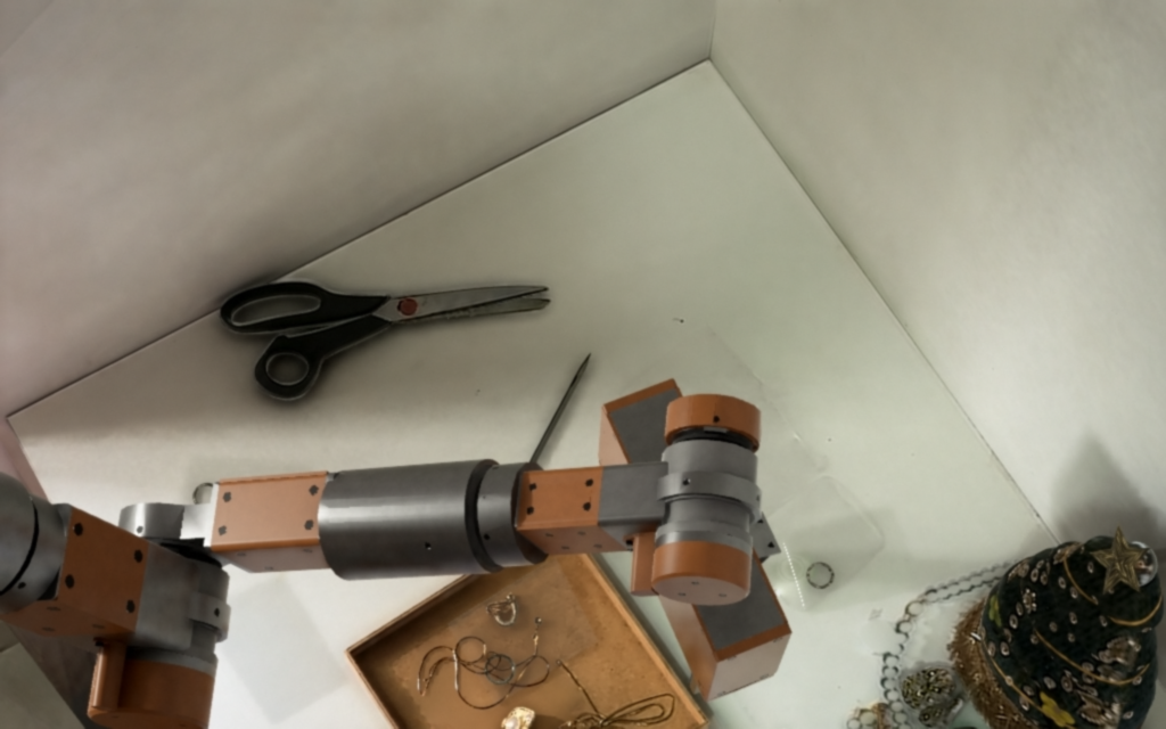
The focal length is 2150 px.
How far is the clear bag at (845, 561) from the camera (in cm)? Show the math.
Actual span ≈ 7.3 cm
Endpoints: (794, 576), (902, 545)
Span in pixels = sqrt((902 - 794)^2 + (576 - 545)^2) = 112 px
Depth = focal length * actual span / span in pixels = 2150 * 7.3 / 112 = 140.1 cm
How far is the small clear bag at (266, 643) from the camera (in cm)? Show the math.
Actual span ≈ 5.5 cm
Endpoints: (223, 672), (298, 622)
Span in pixels = sqrt((298 - 223)^2 + (672 - 622)^2) = 90 px
Depth = focal length * actual span / span in pixels = 2150 * 5.5 / 90 = 131.4 cm
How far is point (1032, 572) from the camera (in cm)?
127.1
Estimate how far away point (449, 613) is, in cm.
135.1
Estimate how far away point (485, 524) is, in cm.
104.8
